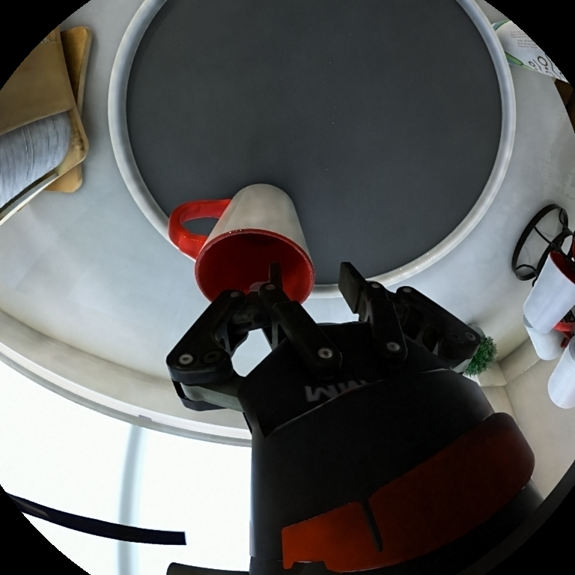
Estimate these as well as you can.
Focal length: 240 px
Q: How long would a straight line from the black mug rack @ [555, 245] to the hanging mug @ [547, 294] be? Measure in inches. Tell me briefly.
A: Around 4.1 inches.
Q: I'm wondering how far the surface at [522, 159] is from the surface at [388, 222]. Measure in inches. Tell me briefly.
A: That's roughly 10.3 inches.
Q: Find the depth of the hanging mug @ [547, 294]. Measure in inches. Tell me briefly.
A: Looks like 8.1 inches.
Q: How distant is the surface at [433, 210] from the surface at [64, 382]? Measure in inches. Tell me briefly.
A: I get 38.8 inches.
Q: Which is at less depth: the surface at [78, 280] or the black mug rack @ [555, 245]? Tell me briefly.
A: The black mug rack @ [555, 245], by the look of it.
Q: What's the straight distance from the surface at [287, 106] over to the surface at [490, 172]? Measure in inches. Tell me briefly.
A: Just about 10.2 inches.
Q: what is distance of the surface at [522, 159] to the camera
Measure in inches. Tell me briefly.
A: Close to 7.7 inches.
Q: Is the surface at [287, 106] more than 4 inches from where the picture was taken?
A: Yes
